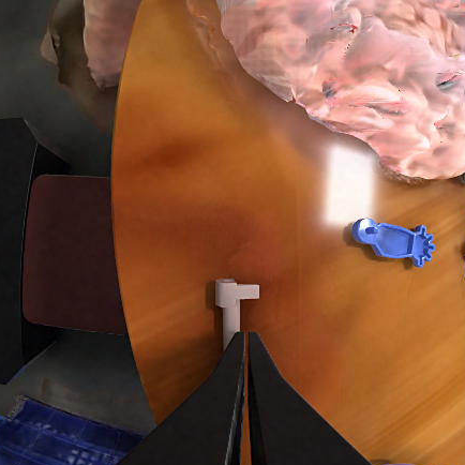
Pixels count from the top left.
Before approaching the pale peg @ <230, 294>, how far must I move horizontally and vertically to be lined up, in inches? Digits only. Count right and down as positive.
(-0.2, -0.6)
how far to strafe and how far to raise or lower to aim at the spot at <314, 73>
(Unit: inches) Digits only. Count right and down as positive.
(+1.0, -3.6)
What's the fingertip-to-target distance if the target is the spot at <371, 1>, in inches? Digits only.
5.2
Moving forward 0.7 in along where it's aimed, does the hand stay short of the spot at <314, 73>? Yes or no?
yes
